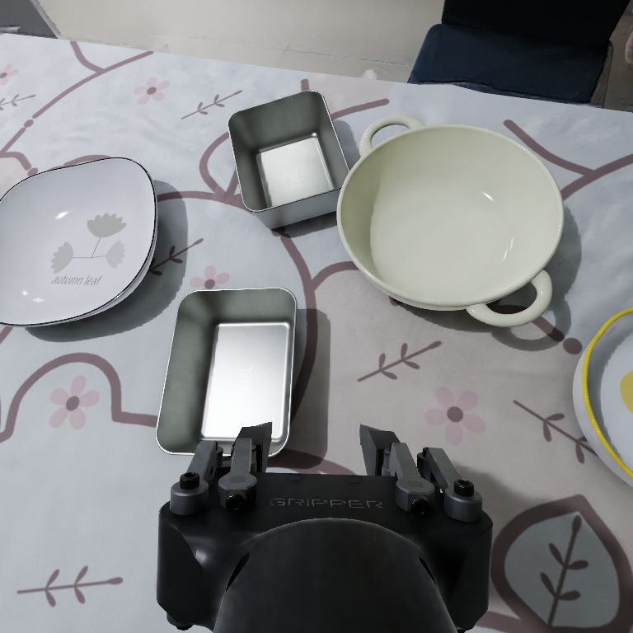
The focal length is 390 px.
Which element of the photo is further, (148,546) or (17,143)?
(17,143)

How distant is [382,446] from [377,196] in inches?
10.63

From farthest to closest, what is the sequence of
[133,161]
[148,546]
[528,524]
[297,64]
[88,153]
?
1. [297,64]
2. [88,153]
3. [133,161]
4. [148,546]
5. [528,524]

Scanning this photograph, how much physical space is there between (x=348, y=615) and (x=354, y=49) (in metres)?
1.893

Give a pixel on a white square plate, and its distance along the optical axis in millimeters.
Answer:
[68,228], 430 millimeters

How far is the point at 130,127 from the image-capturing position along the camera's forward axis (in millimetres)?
483

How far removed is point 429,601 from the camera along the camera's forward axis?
6.8cm

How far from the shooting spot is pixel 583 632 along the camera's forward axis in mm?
248

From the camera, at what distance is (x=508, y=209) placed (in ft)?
1.159

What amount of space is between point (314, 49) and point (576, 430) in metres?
1.785

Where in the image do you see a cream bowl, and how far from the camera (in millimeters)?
[430,194], 378 millimeters

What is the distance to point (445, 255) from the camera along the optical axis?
1.155 ft

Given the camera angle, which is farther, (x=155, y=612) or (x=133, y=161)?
(x=133, y=161)

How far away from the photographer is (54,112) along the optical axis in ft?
1.690

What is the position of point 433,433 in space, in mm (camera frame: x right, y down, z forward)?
(91, 90, 304)

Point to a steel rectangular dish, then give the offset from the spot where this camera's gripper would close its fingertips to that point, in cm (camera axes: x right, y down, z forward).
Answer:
(288, 139), offset (-3.0, -25.9, 20.8)

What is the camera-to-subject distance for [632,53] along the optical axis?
129.1cm

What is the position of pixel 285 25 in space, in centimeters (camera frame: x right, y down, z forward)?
(-13.3, -125.4, 169.4)

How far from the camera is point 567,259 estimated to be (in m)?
0.341

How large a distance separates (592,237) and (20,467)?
0.539 metres
